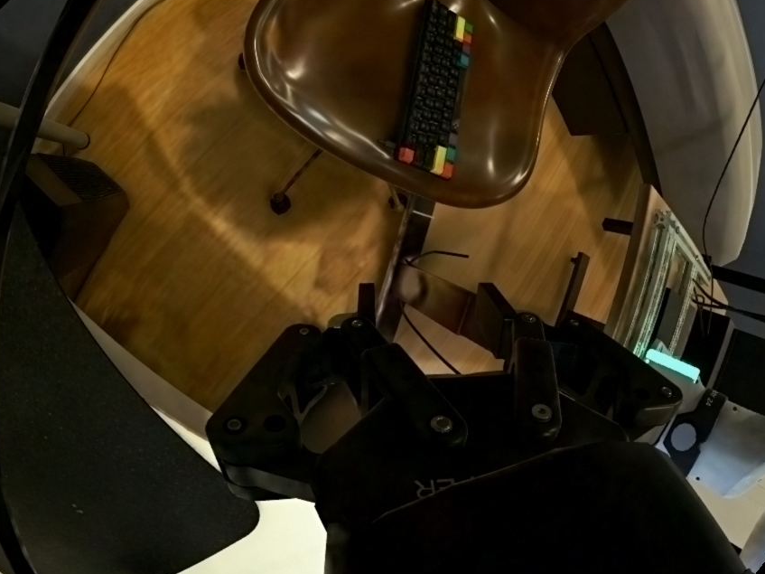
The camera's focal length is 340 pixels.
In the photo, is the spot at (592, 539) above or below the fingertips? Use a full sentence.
The spot at (592, 539) appears below the fingertips in the photo.
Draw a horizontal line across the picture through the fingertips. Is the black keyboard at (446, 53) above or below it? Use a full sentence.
The black keyboard at (446, 53) appears above the fingertips in the picture.
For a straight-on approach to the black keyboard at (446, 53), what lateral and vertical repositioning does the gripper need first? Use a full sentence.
Lining up the fingers on the black keyboard at (446, 53) means moving them 9.3 centimetres right and 22.5 centimetres up.
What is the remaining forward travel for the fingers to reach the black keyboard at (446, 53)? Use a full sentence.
Along the gripper's pointing direction, the black keyboard at (446, 53) lies ahead of the fingertips by 37.7 centimetres.
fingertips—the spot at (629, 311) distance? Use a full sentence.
The gap from the gripper tips to the spot at (629, 311) is around 37.3 centimetres.
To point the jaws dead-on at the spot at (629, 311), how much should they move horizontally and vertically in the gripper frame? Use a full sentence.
In the gripper's own frame, pointing the fingers straight at the spot at (629, 311) calls for a shift of 31.8 centimetres right and 10.7 centimetres down.
